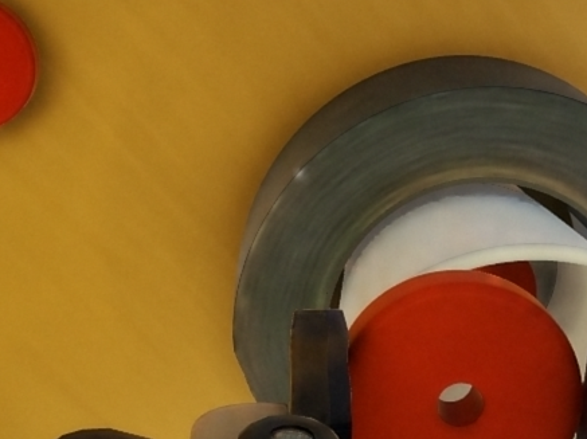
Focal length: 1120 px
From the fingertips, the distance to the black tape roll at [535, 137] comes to 116 mm.
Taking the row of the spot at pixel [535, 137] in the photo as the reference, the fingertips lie below it.
